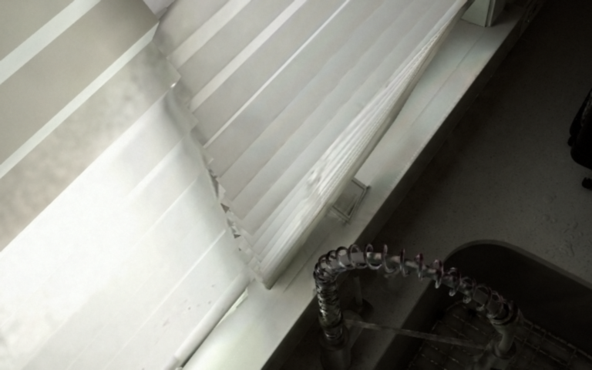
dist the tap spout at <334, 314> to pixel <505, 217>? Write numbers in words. four hundred seventy-three millimetres
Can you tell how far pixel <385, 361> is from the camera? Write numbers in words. one thousand seventy-two millimetres
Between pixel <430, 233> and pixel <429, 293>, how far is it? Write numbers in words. one hundred thirteen millimetres
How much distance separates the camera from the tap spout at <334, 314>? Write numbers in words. eight hundred two millimetres
